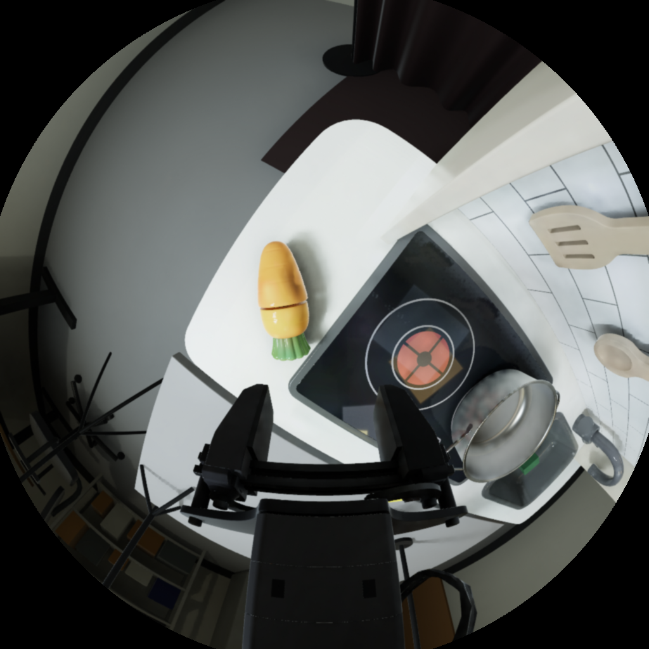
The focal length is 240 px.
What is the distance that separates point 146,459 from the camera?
1.354 ft

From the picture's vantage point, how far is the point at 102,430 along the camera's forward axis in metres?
0.995

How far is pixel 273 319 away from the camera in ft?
0.524

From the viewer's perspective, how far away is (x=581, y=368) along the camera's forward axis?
6.56 inches

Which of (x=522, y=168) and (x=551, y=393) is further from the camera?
(x=551, y=393)

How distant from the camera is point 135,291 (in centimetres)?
77.2

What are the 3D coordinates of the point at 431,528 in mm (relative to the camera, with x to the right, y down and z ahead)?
(290, 551, 420)

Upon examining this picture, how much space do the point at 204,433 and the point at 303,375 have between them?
311mm

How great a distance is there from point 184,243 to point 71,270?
94.3cm

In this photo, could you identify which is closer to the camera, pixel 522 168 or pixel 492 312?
pixel 522 168

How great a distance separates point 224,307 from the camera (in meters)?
0.197

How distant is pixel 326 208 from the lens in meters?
0.176

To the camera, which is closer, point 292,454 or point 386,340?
point 386,340

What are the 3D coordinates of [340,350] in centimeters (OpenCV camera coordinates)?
(1.4, 2.1, 19.6)

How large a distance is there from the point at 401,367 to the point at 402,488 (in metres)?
0.149

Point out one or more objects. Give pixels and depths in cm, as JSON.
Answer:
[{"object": "wooden slotted spatula", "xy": [570, 246], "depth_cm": 7.0}, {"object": "orange toy carrot", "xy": [280, 284], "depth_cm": 15.4}, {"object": "silver pot", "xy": [520, 404], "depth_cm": 19.9}]

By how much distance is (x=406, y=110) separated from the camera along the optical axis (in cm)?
57.3

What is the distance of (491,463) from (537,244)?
228mm
